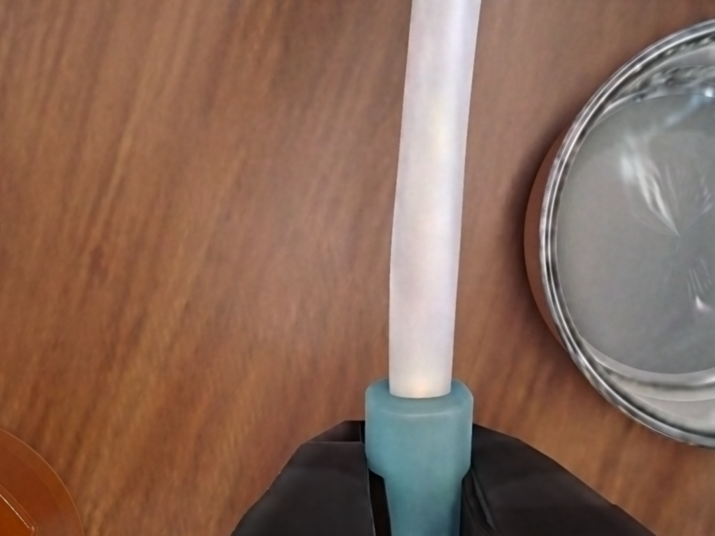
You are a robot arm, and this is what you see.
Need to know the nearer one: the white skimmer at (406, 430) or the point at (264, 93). The white skimmer at (406, 430)
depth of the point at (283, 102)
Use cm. Around 14.5 centimeters
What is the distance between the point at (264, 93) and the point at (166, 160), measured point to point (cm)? Around 3.1 centimeters
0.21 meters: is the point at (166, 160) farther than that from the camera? Nope
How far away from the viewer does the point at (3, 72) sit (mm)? Around 142 millimeters
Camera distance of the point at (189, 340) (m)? Around 0.148 meters
